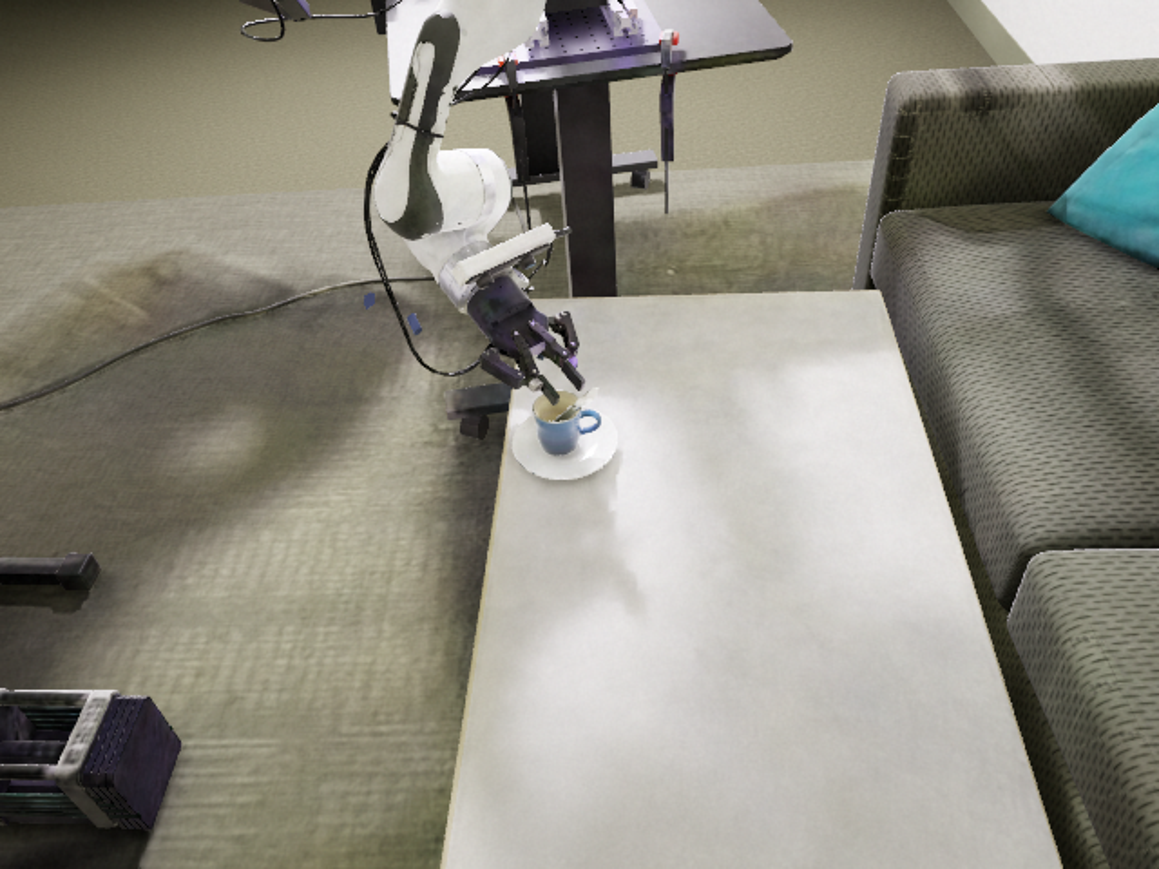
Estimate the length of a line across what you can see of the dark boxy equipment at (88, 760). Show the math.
Physical size ~ 18.7 cm
Endpoints: (88, 823), (90, 691)
Size in the image = sqrt((90 - 88)**2 + (823 - 691)**2) = 132 px
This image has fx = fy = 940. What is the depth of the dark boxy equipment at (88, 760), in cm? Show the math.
Distance = focal length * physical size / size in the image = 940 * 18.7 / 132 = 133.2 cm
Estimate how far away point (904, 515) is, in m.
1.137
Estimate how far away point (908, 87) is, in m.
1.587
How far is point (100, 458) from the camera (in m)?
1.951
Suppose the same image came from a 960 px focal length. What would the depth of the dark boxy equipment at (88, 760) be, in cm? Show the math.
Distance = focal length * physical size / size in the image = 960 * 18.7 / 132 = 136.0 cm
